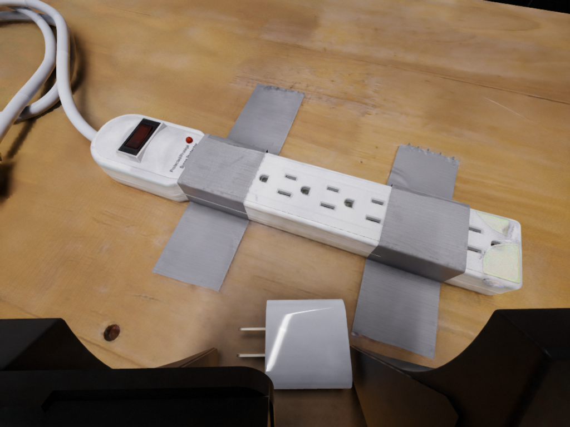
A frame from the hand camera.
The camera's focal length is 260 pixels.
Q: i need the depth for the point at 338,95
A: About 24.4cm.
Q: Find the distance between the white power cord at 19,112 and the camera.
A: Looks like 22.3cm.
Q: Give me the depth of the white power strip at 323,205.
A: Looks like 16.7cm.
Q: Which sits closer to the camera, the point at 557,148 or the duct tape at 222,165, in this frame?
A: The duct tape at 222,165 is closer to the camera.
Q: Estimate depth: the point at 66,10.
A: Looks like 31.4cm.
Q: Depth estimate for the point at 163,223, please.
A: 19.1cm or so.
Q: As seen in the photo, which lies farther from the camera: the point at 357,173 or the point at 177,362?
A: The point at 357,173, by depth.
